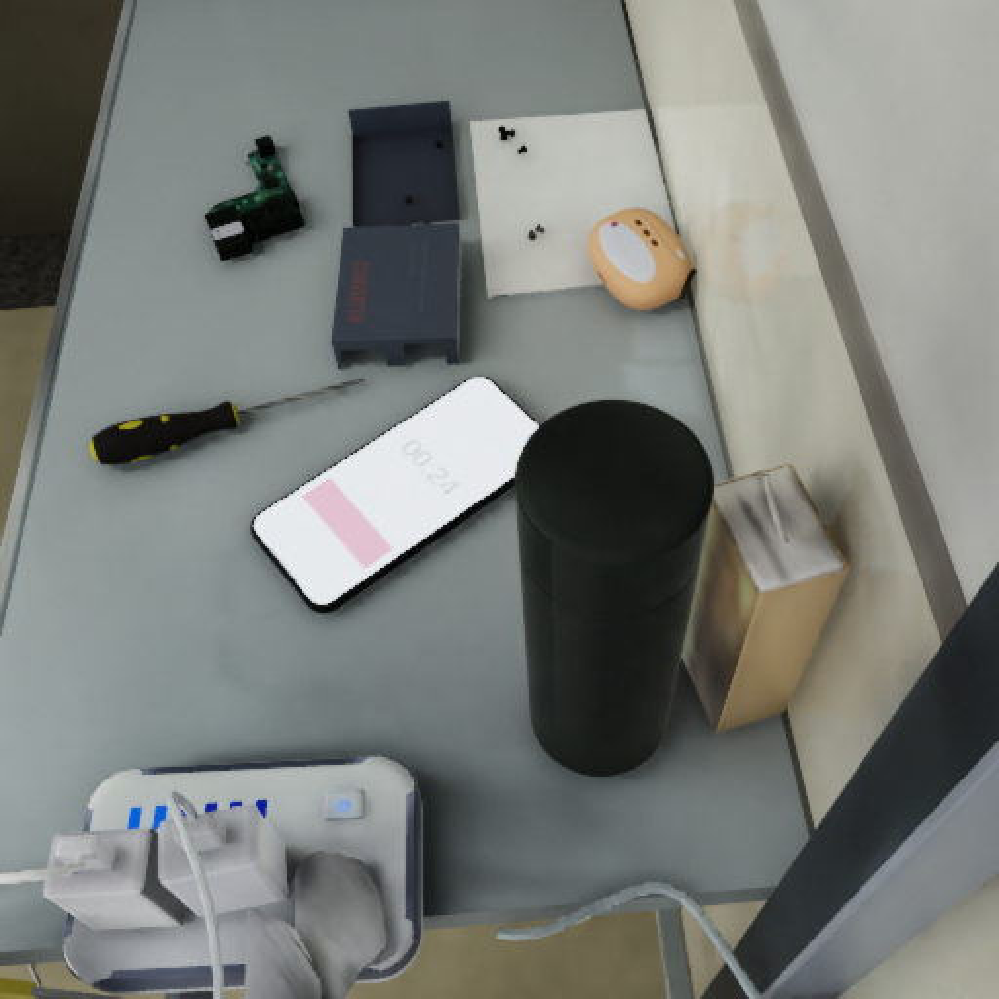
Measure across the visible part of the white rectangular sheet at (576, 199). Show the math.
Actual size ≈ 12.5 cm
Edges: (478, 209), (665, 191)
Size in the image = √((665 − 478)² + (209 − 191)²) = 188 px
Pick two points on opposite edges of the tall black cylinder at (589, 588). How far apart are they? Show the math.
Actual size ≈ 6.3 cm
Edges: (521, 588), (694, 588)
Size in the image = 694 − 521 = 173 px
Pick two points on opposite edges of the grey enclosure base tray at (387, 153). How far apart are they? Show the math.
Actual size ≈ 7.0 cm
Edges: (353, 169), (454, 160)
Size in the image = √((454 − 353)² + (169 − 160)²) = 101 px
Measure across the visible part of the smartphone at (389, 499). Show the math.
Actual size ≈ 16.3 cm
Edges: (281, 572), (524, 409)
Size in the image = √((524 − 281)² + (572 − 409)²) = 293 px
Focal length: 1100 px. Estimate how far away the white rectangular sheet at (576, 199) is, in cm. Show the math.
Depth = focal length × actual size / size in the image = 1100 × 12.5 / 188 = 73.1 cm
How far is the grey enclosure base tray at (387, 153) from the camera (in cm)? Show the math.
Depth = focal length × actual size / size in the image = 1100 × 7.0 / 101 = 76.2 cm
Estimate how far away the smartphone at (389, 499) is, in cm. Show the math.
Depth = focal length × actual size / size in the image = 1100 × 16.3 / 293 = 61.2 cm
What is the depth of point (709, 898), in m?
0.490
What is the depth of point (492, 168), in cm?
75.1
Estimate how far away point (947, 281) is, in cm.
33.8
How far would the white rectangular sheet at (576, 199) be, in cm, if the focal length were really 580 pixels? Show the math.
Depth = focal length × actual size / size in the image = 580 × 12.5 / 188 = 38.6 cm
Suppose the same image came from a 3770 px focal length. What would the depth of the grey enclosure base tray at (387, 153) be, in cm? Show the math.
Depth = focal length × actual size / size in the image = 3770 × 7.0 / 101 = 261.3 cm
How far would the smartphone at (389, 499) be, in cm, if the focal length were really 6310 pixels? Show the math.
Depth = focal length × actual size / size in the image = 6310 × 16.3 / 293 = 351.0 cm
